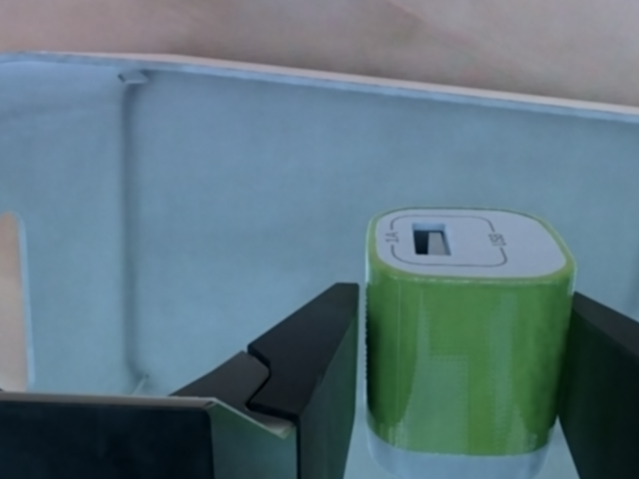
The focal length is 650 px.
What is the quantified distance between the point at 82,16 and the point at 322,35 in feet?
0.237

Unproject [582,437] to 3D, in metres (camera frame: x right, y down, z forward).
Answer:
(0.036, 0.027, 0.090)

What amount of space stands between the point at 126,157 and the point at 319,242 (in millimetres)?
66

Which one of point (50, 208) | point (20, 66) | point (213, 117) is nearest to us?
point (20, 66)

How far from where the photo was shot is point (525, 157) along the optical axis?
197 mm

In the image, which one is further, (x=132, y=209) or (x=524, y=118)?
(x=132, y=209)

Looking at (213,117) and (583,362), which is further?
(213,117)

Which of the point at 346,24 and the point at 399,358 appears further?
the point at 346,24

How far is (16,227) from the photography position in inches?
8.87

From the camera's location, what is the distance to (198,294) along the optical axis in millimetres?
225

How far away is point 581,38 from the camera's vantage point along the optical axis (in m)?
0.184

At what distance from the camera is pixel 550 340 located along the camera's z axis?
88mm

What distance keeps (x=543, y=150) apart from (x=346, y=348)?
0.436 feet

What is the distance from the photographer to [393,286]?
0.286 ft

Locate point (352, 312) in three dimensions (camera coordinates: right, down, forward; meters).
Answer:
(0.005, 0.010, 0.092)

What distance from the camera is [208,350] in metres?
0.233

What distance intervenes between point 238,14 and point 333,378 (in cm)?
14.3

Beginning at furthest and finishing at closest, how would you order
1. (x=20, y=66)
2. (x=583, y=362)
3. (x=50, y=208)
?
(x=50, y=208) → (x=20, y=66) → (x=583, y=362)

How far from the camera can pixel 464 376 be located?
0.089m

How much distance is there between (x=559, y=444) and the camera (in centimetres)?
23.2

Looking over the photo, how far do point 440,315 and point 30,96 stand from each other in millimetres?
115

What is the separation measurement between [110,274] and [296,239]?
0.060m

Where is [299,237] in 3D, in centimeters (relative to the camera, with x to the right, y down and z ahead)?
(-0.7, -0.1, 21.4)
